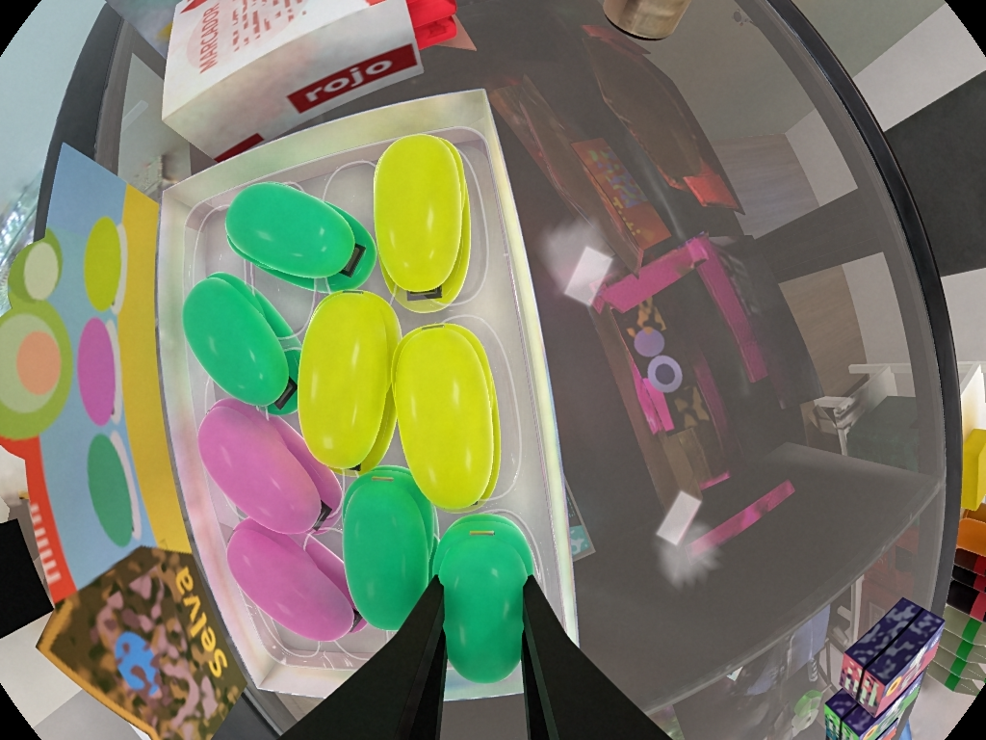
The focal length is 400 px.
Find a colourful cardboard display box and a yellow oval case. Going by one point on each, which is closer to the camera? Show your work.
Colourful cardboard display box: pixel (83, 487), depth ~ 6.4 cm
Yellow oval case: pixel (424, 394), depth ~ 10.5 cm
Compare the depths: 6.4 < 10.5
Closer: colourful cardboard display box
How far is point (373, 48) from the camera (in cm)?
11.1
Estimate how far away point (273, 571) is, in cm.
10.5
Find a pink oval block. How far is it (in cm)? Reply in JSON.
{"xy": [248, 474], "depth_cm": 10.3}
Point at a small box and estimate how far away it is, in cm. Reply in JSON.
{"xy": [853, 649], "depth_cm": 13.3}
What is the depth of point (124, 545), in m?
0.073
